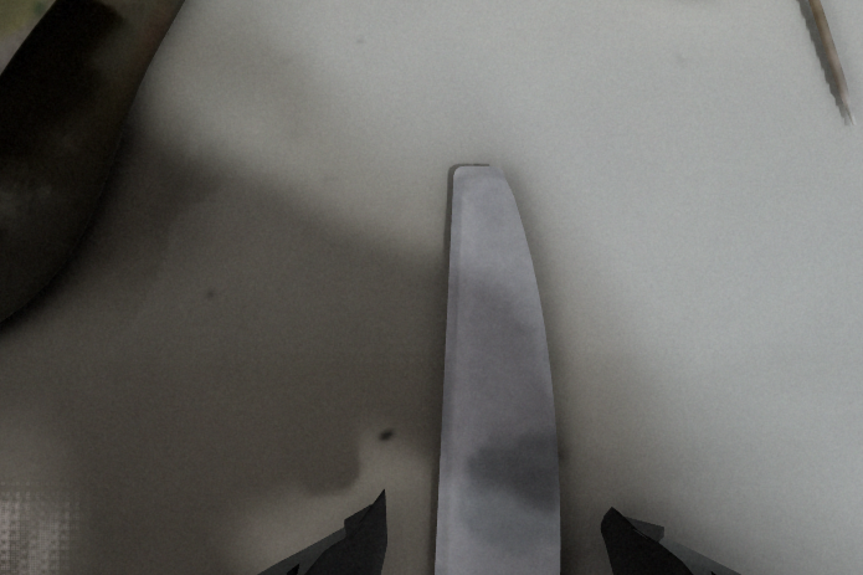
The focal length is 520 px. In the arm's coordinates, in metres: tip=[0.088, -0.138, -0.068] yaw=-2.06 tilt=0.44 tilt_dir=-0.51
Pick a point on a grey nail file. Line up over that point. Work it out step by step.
Grey nail file: pixel (479, 561)
Where the gripper would land: (508, 519)
Offset right in the image ~ -0.008 m
Offset up in the image ~ -0.009 m
Image right, in the arm's axes = (cos(yaw), sin(yaw)) = (cos(-2.06), sin(-2.06)) = (-0.470, -0.883)
Image up, in the arm's axes = (-sin(yaw), cos(yaw)) = (0.883, -0.470)
Move = offset right * image right + offset up * image up = -0.008 * (-0.470, -0.883) + (-0.009) * (0.883, -0.470) = (-0.004, 0.011) m
New position = tip + move = (0.088, -0.138) + (-0.004, 0.011) = (0.084, -0.127) m
Distance to move = sqrt((-0.004)**2 + 0.011**2) = 0.012 m
Lined up before moving (within 0.02 m)? 0.012 < 0.02, so yes
